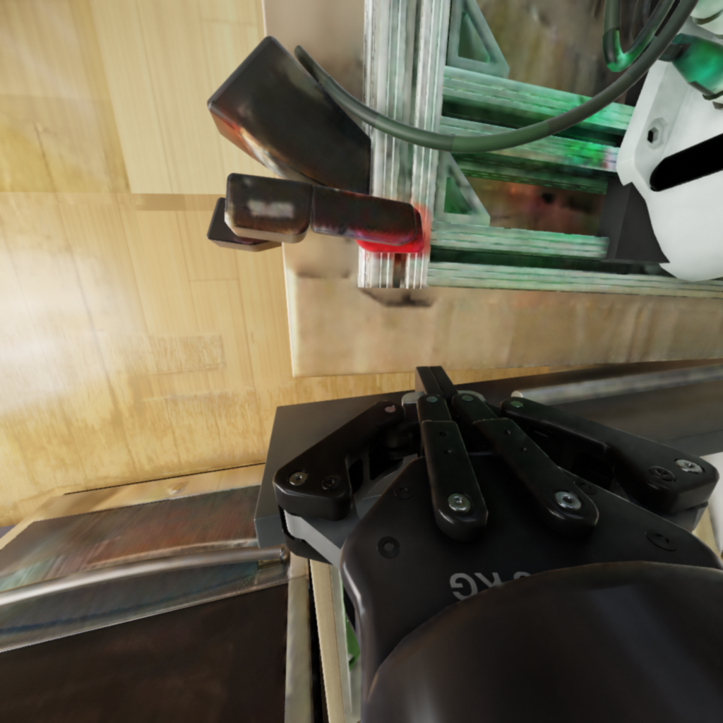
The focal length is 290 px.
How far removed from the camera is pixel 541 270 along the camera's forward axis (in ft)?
0.638

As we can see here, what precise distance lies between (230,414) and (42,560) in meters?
0.508

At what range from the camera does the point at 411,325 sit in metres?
0.227

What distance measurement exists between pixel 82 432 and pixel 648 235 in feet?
4.286

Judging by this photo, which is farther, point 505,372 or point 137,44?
point 505,372

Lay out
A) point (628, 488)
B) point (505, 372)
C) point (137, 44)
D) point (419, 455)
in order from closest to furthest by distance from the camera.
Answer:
point (628, 488), point (419, 455), point (137, 44), point (505, 372)

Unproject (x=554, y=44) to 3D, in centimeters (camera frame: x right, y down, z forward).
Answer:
(13.0, -21.4, 19.7)

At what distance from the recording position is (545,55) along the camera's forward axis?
19.8cm

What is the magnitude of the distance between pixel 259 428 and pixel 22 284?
2.449ft

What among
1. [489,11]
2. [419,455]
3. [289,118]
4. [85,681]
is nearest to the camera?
[419,455]

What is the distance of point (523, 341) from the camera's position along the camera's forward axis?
0.252 m

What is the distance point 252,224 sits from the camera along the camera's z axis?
0.129 m

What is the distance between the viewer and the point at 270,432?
102.8 centimetres

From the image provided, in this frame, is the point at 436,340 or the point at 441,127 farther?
the point at 436,340

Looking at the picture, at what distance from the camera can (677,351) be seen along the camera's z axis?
0.961ft

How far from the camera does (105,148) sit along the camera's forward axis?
75.7cm

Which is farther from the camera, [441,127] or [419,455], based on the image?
[441,127]

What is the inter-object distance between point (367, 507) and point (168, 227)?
3.204 ft

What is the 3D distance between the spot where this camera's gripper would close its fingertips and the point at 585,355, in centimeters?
19.7

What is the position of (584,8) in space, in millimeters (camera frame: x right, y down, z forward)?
(149, -236, 195)

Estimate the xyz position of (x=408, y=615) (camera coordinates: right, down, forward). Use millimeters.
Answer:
(9, 47, 55)

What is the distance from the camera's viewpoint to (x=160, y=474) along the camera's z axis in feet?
3.226

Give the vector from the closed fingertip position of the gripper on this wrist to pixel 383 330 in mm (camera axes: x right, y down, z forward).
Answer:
(-21, -35, 53)

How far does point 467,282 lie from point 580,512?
0.147m

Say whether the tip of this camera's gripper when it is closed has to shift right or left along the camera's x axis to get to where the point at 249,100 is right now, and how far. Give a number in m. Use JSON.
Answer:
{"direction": "left", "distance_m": 0.094}

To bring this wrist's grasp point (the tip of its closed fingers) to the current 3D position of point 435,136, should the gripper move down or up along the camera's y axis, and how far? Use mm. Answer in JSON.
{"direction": "up", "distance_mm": 112}

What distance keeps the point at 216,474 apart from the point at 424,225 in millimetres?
1037
